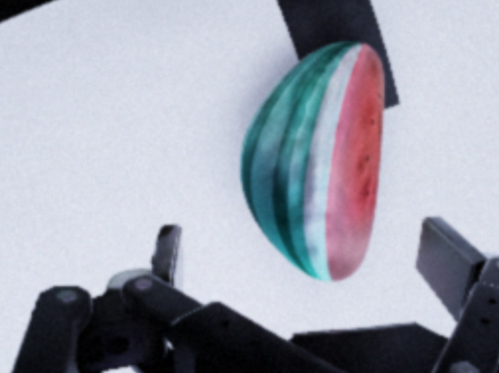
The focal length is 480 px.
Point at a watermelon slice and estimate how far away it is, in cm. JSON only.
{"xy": [302, 123], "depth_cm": 20.4}
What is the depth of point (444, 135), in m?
0.258
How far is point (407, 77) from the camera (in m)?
0.249
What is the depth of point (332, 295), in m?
0.287
